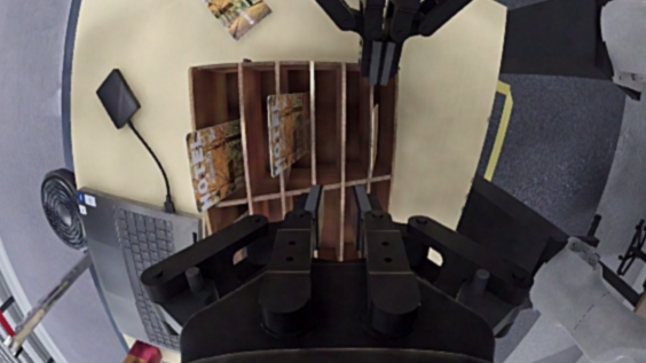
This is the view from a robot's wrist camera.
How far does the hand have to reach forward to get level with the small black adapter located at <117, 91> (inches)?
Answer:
5.4 inches.
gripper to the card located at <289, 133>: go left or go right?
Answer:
Left.
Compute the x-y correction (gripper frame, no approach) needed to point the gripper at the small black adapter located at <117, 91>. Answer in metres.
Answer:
Left 0.280 metres, up 0.084 metres.
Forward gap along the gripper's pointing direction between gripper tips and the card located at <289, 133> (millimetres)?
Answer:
57 millimetres.
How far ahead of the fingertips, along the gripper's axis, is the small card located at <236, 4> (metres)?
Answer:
0.159 metres.
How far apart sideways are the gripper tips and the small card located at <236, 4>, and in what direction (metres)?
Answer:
Left 0.113 metres.
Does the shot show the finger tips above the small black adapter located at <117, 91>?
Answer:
No.
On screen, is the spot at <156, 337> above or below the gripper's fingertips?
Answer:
Below.
